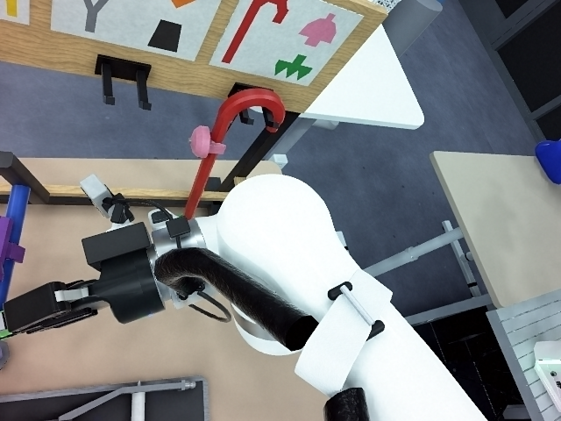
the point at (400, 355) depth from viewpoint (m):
0.231
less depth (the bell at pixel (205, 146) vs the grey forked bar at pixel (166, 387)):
bell
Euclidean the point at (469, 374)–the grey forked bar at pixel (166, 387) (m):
1.438
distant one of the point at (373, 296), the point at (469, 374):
point at (469, 374)
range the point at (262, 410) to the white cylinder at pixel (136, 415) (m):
0.214
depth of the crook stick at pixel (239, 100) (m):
0.456
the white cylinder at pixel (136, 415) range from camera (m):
0.569
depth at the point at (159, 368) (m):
0.631
